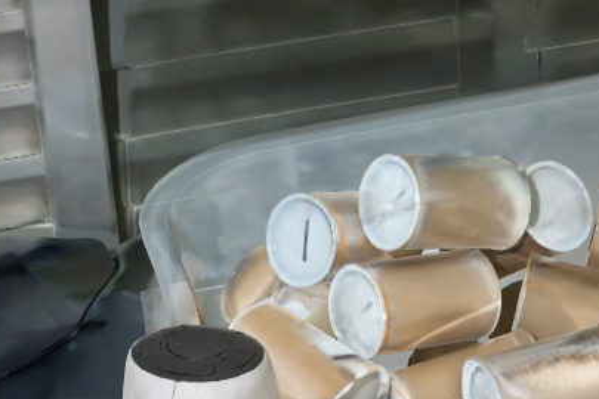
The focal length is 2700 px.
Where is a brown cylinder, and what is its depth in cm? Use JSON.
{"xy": [491, 188], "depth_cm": 180.8}
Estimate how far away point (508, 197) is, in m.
1.815
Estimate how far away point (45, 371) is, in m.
1.811
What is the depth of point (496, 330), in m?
1.944
